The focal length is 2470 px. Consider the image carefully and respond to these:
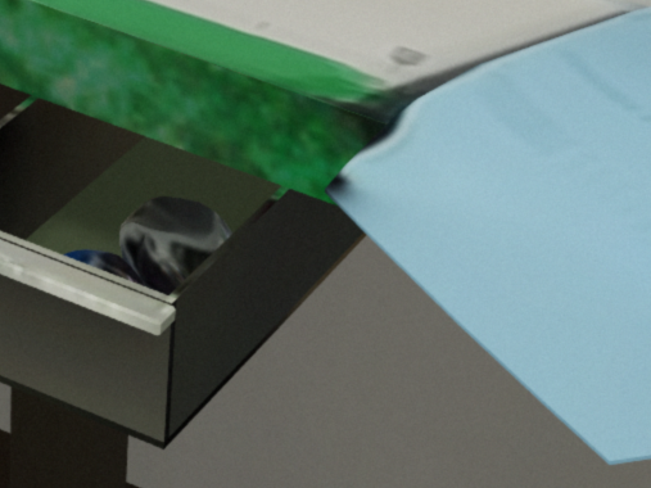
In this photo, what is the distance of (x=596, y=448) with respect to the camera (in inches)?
27.30

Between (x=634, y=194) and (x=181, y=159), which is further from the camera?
(x=181, y=159)

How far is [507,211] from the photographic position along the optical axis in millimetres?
768

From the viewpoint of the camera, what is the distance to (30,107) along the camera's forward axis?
0.870 meters

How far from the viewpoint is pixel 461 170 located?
2.568ft

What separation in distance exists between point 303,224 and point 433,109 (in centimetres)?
8.1

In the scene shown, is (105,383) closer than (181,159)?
Yes

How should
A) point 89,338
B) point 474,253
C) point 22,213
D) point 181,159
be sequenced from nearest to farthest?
point 474,253
point 89,338
point 22,213
point 181,159

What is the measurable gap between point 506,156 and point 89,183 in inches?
8.12

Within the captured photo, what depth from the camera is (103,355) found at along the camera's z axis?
2.645 feet

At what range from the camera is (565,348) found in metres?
0.724

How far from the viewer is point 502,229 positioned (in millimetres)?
763

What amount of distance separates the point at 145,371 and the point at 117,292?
0.107 ft

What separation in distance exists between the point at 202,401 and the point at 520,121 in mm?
143

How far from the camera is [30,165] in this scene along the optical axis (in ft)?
2.901

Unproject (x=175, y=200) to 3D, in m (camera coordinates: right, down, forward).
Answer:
(-0.051, -0.015, 0.847)

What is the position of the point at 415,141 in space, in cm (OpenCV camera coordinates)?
(2.9, -3.3, 79.2)

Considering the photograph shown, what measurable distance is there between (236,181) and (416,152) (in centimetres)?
16.6

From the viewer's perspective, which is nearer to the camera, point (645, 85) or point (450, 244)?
point (450, 244)

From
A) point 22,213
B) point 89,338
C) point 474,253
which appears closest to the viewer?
point 474,253

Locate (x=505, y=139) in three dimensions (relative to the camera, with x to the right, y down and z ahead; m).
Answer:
(0.058, -0.034, 0.793)

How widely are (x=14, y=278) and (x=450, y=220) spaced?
0.142 meters

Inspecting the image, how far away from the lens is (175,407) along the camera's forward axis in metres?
0.812
